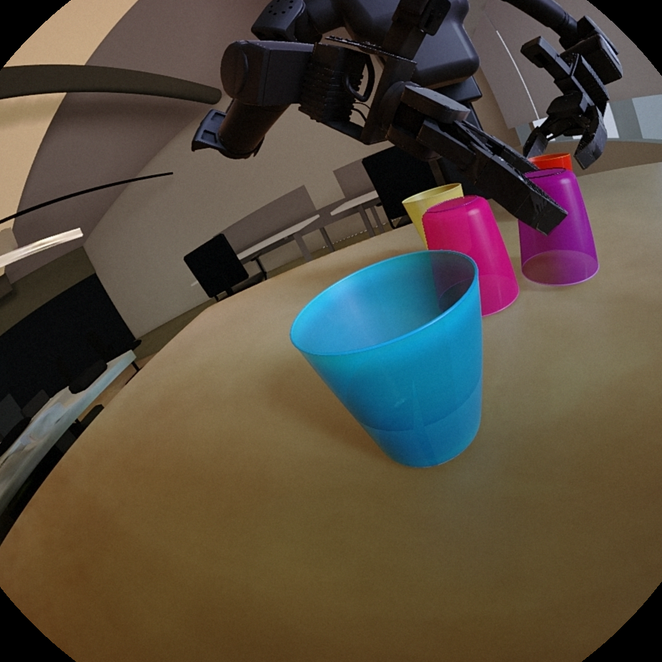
What is the depth value of the blue plastic cup at pixel <430, 374>? In cm, please. Tell me briefly.
Answer:
About 8.4 centimeters.
Distance of the purple plastic cup at pixel <572, 242> from the lens? In cm, please. Tell me briefly.
Answer:
Depth: 15.6 centimeters.
Compare the depth of the spot at <241, 564> and the spot at <63, 500>. Which is farther? Tell me briefly.
Answer:
The farther one is the spot at <63, 500>.
please estimate depth for the spot at <306, 112>
In cm, please. Tell me briefly.
Answer:
Its depth is about 24.5 centimeters.
The spot at <259, 116> is less than 55 centimeters from camera, true?
Answer:
yep
